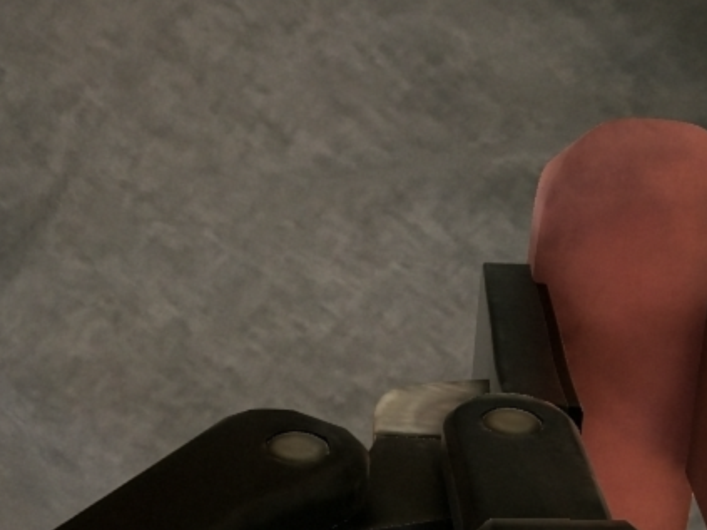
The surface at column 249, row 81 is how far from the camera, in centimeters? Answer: 62.2 cm.
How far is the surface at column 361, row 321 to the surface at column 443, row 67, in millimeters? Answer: 136 mm.
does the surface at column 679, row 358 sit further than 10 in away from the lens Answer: No.
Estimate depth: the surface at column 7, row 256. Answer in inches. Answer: 26.7 in.
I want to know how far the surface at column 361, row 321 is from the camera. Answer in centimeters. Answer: 69.3 cm.
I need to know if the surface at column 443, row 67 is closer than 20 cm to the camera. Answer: No.
